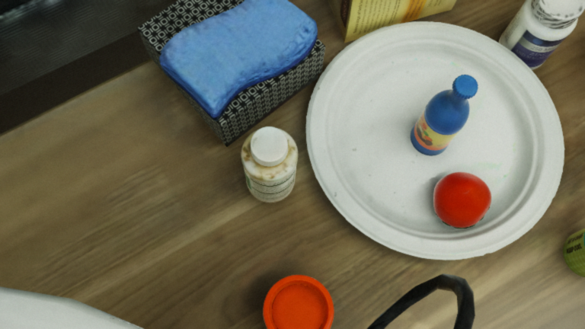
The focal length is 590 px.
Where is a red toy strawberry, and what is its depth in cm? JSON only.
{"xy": [471, 194], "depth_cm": 45.5}
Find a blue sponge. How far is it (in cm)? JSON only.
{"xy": [237, 58], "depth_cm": 45.1}
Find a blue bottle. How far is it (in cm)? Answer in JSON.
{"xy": [440, 110], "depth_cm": 44.5}
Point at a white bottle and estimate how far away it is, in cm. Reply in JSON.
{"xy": [543, 40], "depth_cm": 49.2}
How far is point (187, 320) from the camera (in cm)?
47.0
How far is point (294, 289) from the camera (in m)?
0.430
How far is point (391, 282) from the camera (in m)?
0.483
